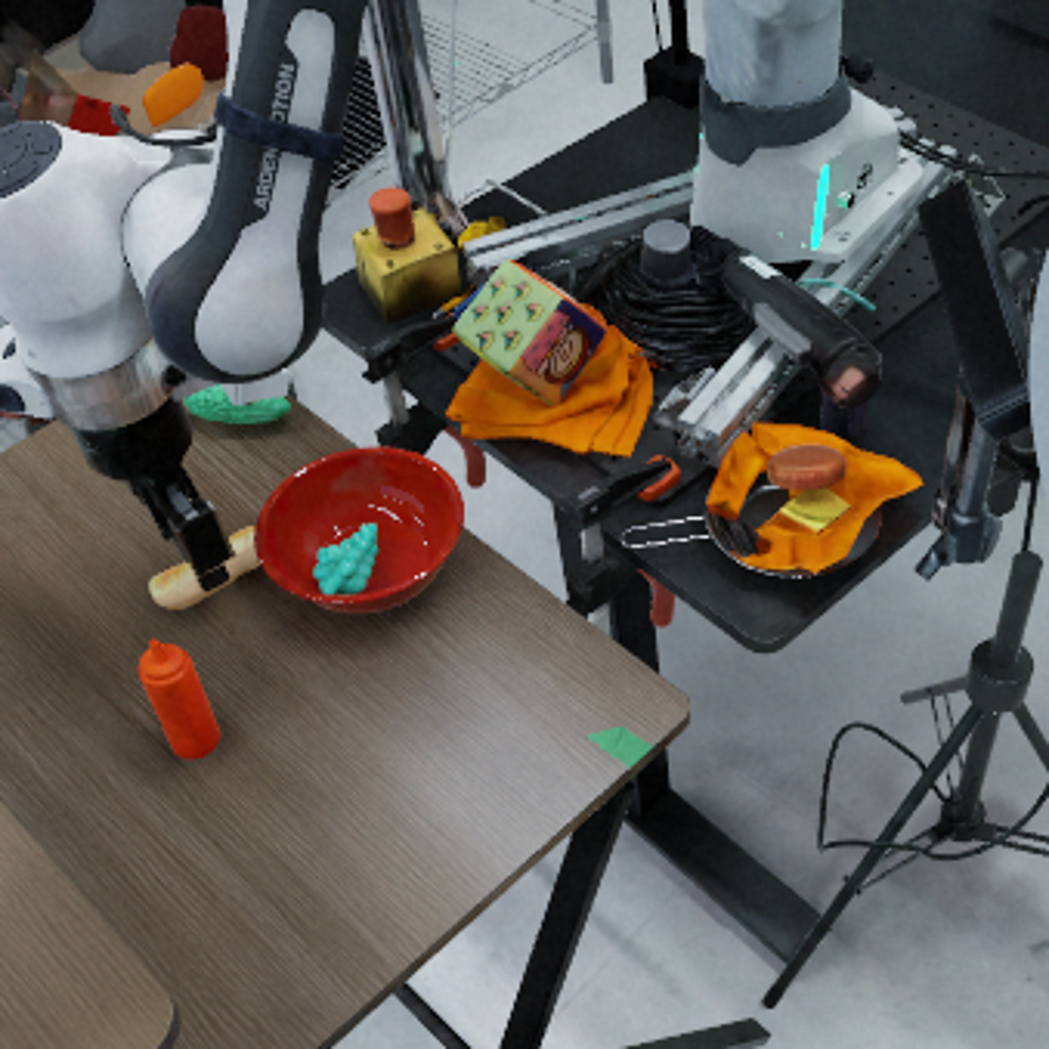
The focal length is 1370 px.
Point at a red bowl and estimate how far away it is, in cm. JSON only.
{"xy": [354, 484], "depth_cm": 110.2}
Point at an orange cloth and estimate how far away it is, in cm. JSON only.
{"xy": [608, 391], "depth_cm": 115.0}
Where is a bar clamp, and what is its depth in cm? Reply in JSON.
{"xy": [589, 509], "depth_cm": 105.3}
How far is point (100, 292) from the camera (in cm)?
82.2
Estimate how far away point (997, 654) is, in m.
1.28
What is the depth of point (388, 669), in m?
1.02
